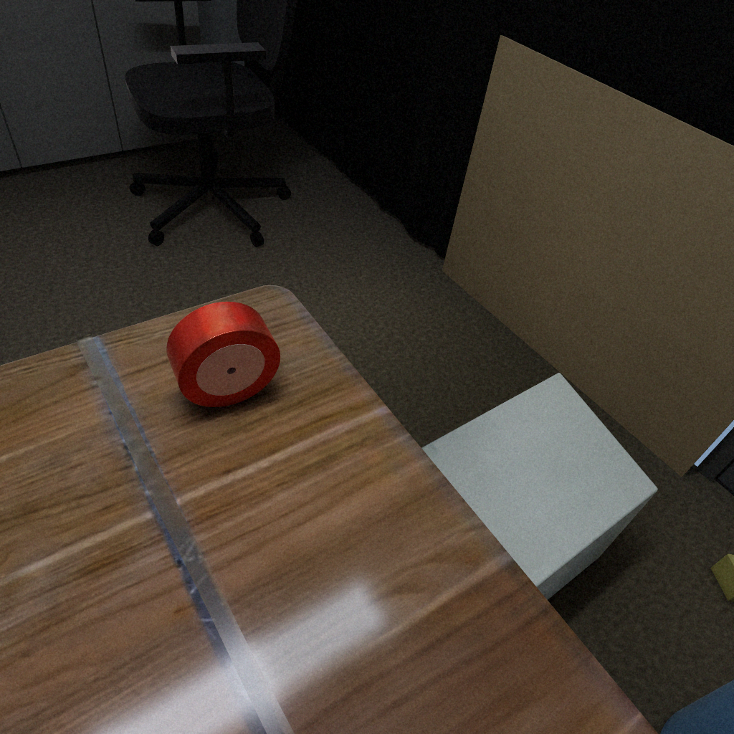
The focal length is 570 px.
[request] Give me the range from the camera to pixel 318,487.
[reply] About 48.4 cm from the camera.
[request] Please report the distance between the lens and the red tape roll seen at 208,370.
[reply] The depth is 49.0 cm.
[request] Estimate the distance between the camera and pixel 173,497.
[reply] 46.4 cm.
[request] Please estimate how far pixel 481,408 lies from the red tape roll seen at 208,370.
[reply] 134.3 cm or so.
[request] farther from camera: pixel 481,408 than pixel 272,306? Write 1 for yes and 0 for no.
[reply] 1
